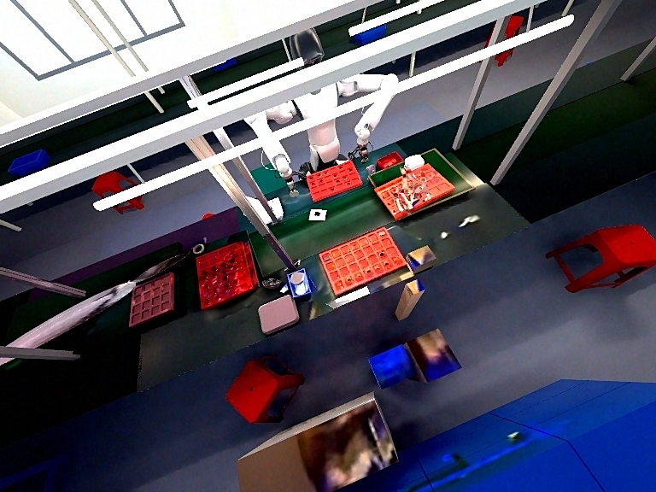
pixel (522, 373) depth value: 1.63 metres
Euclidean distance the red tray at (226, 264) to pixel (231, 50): 1.11 metres
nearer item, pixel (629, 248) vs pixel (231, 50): Pixel (231, 50)
